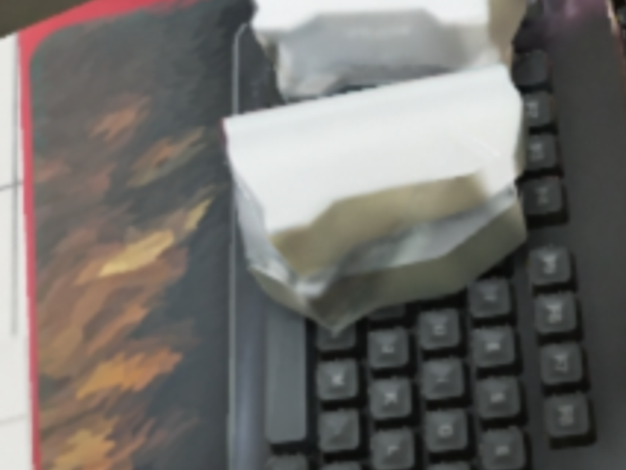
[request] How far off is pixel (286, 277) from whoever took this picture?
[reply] 498 millimetres.
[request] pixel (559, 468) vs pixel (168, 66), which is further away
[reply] Pixel (168, 66).
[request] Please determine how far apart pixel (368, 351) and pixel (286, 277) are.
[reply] 42 millimetres.
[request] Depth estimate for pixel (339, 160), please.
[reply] 473 millimetres.
